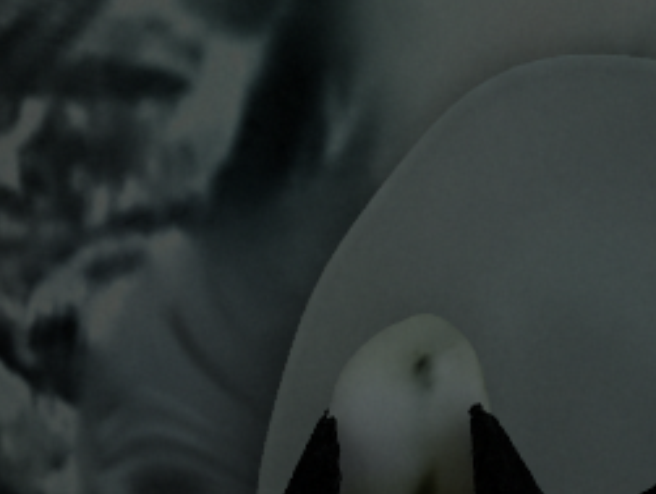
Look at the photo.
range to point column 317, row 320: 6.1in
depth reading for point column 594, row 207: 5.7in
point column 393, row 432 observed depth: 4.0in
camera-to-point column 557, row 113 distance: 5.5in
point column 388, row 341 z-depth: 4.5in
